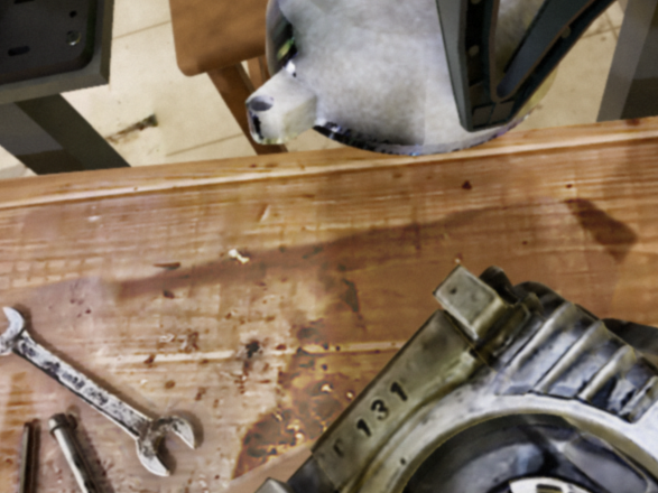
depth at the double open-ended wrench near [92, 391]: 0.364 meters
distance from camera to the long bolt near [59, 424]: 0.356 meters
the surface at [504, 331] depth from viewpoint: 0.209 meters
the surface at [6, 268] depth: 0.408 meters
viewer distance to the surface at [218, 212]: 0.395 meters
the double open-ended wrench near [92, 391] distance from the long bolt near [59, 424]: 0.021 meters
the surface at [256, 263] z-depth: 0.377 meters
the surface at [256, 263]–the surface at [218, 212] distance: 0.041 meters
